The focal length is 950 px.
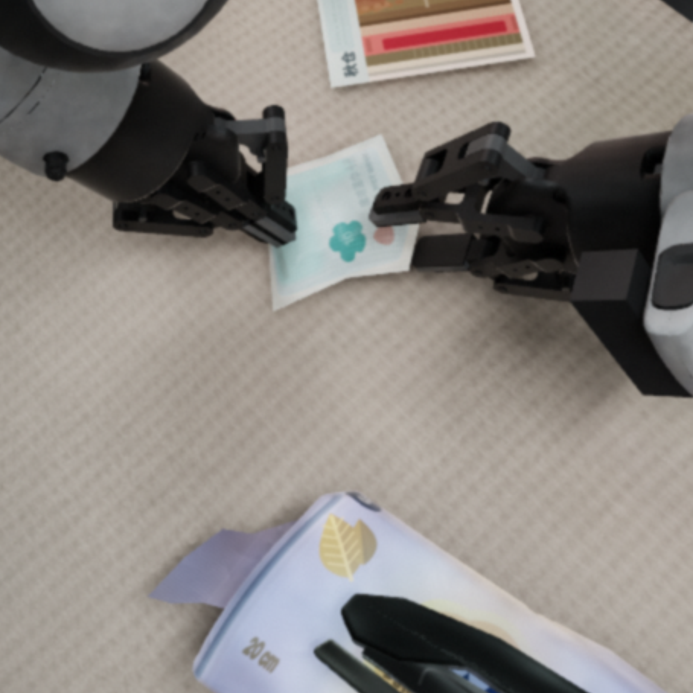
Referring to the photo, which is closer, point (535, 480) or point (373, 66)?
point (535, 480)

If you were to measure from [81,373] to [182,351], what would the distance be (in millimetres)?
63

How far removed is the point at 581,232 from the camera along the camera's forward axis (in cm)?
45.3

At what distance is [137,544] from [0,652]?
91mm

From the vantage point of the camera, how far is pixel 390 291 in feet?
1.92

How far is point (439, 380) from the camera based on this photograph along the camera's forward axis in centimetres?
55.9

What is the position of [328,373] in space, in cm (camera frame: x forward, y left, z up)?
(56.4, 1.1, -1.6)

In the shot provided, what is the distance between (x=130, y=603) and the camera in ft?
1.69

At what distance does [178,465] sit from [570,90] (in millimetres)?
356

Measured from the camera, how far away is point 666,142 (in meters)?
0.44

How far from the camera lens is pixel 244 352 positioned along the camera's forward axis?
1.876 ft

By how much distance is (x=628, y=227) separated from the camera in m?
0.44

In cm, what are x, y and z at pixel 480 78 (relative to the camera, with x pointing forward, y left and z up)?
(64.6, -9.1, 18.3)

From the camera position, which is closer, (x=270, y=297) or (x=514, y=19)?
(x=270, y=297)

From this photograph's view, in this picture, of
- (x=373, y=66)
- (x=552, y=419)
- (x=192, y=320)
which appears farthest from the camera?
(x=373, y=66)

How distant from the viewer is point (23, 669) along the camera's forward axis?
50.4 cm

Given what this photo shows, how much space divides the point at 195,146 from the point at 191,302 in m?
0.13
